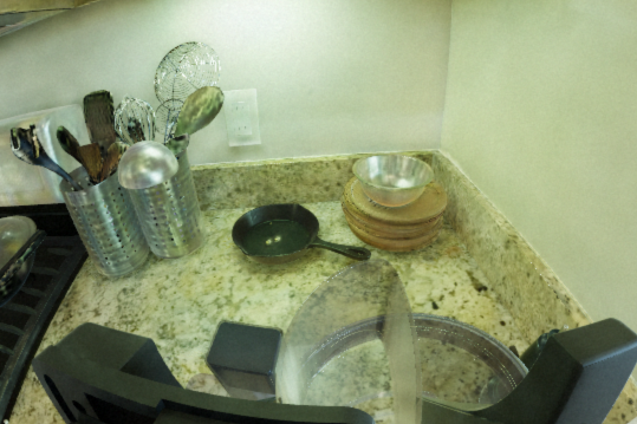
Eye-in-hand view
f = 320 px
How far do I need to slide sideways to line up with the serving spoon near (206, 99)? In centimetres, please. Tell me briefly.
About 20.8 centimetres left, I think.
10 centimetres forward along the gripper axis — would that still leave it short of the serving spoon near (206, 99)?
yes
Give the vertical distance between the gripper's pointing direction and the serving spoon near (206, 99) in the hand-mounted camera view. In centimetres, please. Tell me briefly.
A correction of 17.4 centimetres up.
